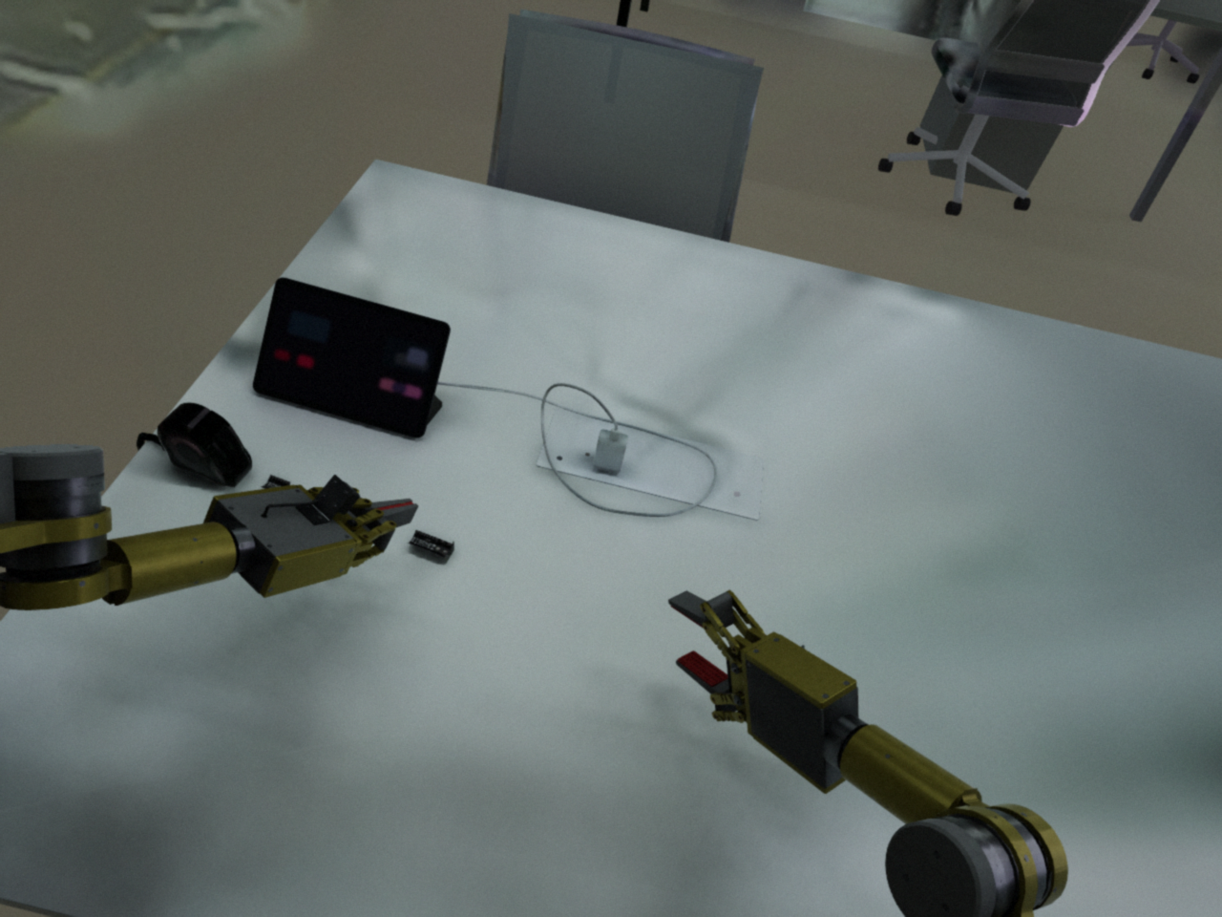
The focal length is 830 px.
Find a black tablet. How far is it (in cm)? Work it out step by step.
Location: (353, 345)
Edge pixels: (263, 333), (437, 382)
Size in the image = sqrt((437 - 263)**2 + (382 - 333)**2) = 181 px
Physical size ~ 23.0 cm
Depth = focal length * physical size / size in the image = 830 * 23.0 / 181 = 105.5 cm
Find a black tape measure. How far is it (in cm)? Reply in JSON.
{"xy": [186, 437], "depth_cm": 90.5}
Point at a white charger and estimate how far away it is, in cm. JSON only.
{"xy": [610, 460], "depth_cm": 103.9}
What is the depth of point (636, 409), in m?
1.14
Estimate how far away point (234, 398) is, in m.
1.05
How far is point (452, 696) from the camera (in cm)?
82.6
